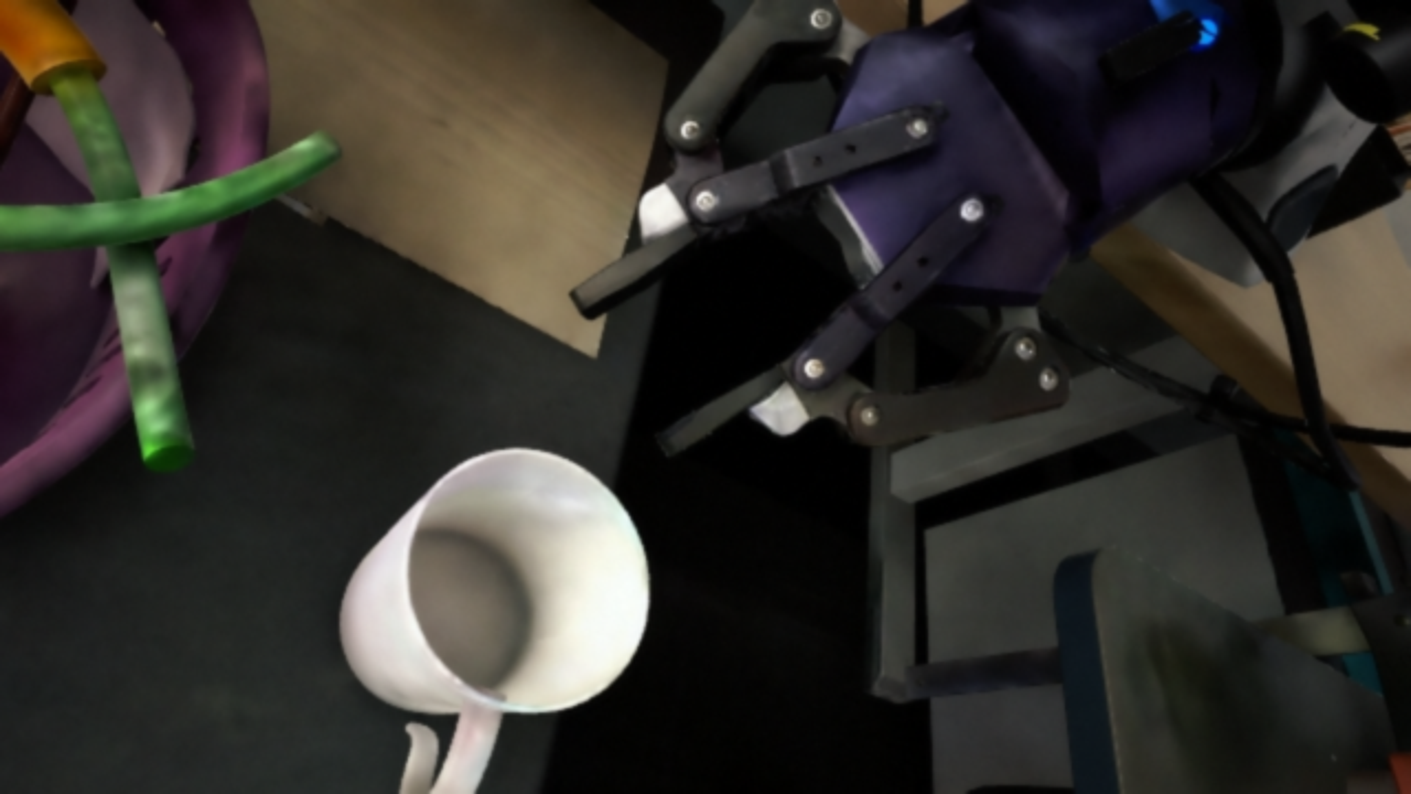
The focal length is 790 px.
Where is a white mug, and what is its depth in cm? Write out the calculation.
Location: (569, 603)
Endpoints: (379, 697), (621, 505)
Span in the image = sqrt((621 - 379)**2 + (697 - 505)**2) = 309 px
True span ~ 9.6 cm
Depth = focal length * true span / span in the image = 790 * 9.6 / 309 = 24.5 cm
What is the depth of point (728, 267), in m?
1.357
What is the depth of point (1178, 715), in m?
0.243
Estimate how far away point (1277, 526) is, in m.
0.891
